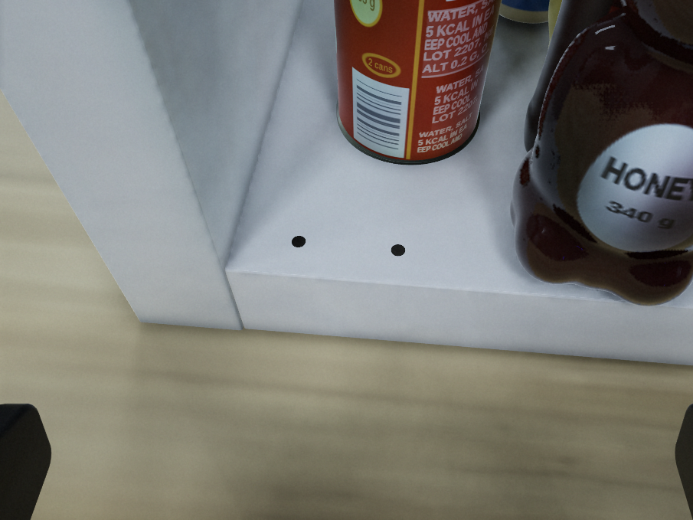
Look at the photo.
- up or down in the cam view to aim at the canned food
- Up, in its own frame.
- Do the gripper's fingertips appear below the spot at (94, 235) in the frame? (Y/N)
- Y.
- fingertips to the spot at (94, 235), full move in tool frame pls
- Move 8.3cm left, 2.6cm down and 9.9cm forward.
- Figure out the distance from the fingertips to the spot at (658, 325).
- It's 14.6cm.
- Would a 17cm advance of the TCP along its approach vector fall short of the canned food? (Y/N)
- N
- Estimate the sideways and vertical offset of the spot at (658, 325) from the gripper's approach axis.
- Move the gripper 8.8cm right and 5.9cm down.
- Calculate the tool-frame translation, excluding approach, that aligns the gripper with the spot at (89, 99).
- Move 6.4cm left and 2.2cm up.
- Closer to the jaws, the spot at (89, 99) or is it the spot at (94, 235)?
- Closest is the spot at (89, 99).
